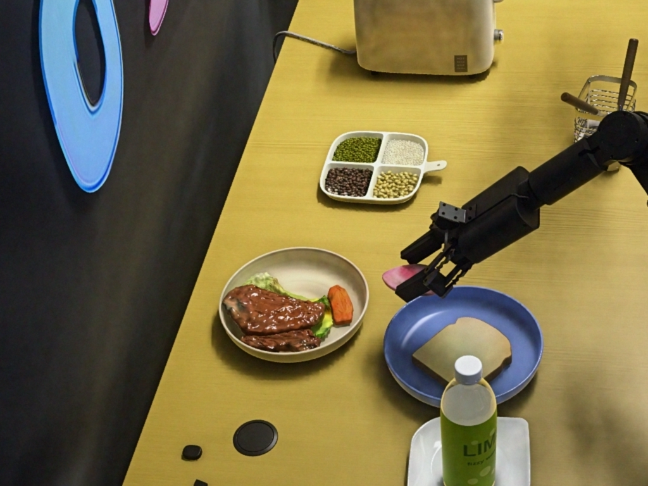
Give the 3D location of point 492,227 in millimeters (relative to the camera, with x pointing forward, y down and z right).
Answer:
(1459, -18, 200)

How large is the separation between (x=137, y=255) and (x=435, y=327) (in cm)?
42.7

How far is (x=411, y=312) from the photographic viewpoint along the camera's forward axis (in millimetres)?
1671

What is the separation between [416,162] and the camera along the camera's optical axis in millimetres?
1918

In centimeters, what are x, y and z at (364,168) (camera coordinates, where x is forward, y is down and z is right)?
(191.7, -11.6, 6.3)

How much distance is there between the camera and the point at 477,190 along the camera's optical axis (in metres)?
1.87

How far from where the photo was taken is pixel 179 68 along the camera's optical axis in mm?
1873

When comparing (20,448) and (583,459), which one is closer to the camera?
(20,448)

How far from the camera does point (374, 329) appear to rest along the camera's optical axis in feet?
5.52

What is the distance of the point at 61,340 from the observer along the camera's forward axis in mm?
1341

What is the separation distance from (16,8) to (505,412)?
77.5 centimetres

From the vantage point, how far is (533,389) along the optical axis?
1576 millimetres

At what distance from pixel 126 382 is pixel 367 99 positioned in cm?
66.7

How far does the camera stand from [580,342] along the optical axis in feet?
5.33

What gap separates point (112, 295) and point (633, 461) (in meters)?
0.68

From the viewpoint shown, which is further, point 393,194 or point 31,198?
point 393,194

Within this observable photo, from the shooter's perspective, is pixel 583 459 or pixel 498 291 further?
pixel 498 291
